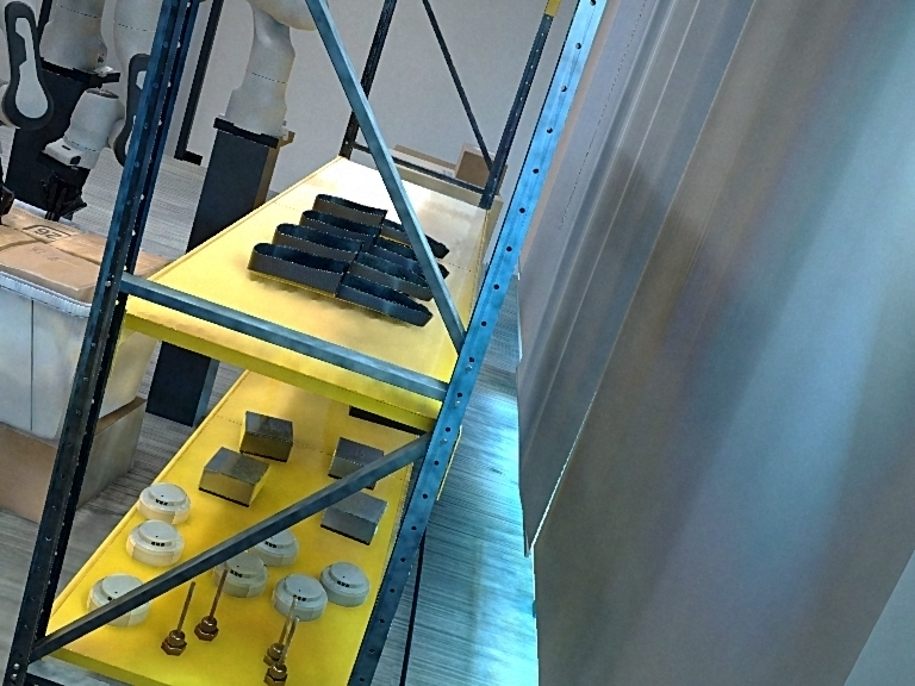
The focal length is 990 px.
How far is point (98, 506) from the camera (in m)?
2.262
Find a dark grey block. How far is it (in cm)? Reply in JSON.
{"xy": [355, 521], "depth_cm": 203.3}
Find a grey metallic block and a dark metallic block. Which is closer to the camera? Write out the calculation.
Grey metallic block: pixel (230, 475), depth ≈ 200.6 cm
Dark metallic block: pixel (260, 444), depth ≈ 223.1 cm
Comparison: 200.6 < 223.1
Closer to the camera: grey metallic block
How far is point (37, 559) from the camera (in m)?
1.383
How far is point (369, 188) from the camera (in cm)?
276.9
